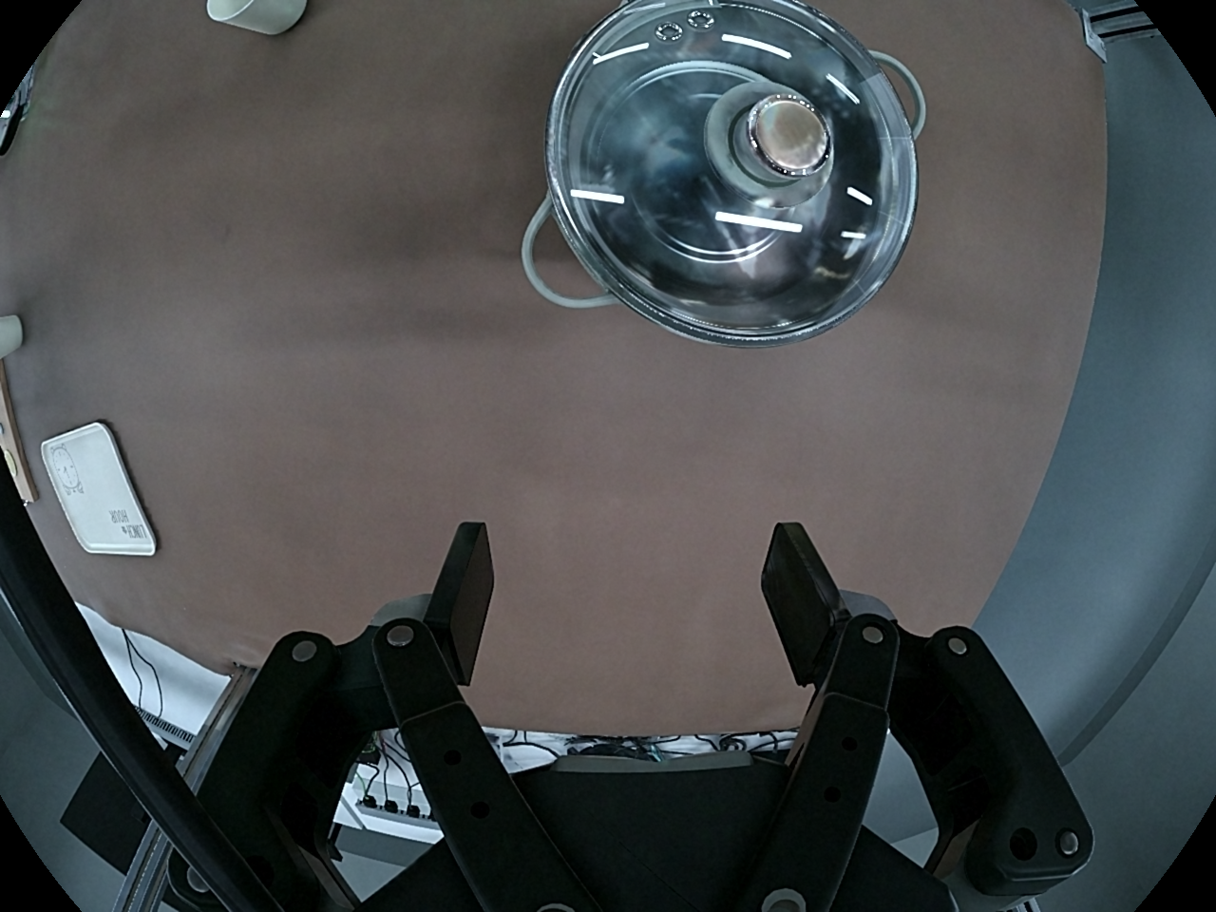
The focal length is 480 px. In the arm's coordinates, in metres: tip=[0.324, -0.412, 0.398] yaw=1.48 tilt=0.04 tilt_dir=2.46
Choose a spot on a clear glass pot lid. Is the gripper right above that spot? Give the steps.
Clear glass pot lid: pixel (696, 137)
Spot straight below the gripper: (605, 334)
Gap right in the image ≈ 0.044 m
Gap up in the image ≈ 0.138 m
Image right, in the arm's axes = (cos(yaw), sin(yaw)) = (cos(1.48), sin(1.48)) = (0.091, 0.996)
Image up, in the arm's axes = (-sin(yaw), cos(yaw)) = (-0.996, 0.091)
Move = gap right * image right + gap up * image up = 0.044 * (0.091, 0.996) + 0.138 * (-0.996, 0.091) = (-0.133, 0.056) m
New position = tip + move = (0.324, -0.412) + (-0.133, 0.056) = (0.191, -0.356) m
Length of the move = sqrt((-0.133)^2 + 0.056^2) = 0.144 m
Lined up (within 0.02 m)? 0.144 >= 0.02, so no
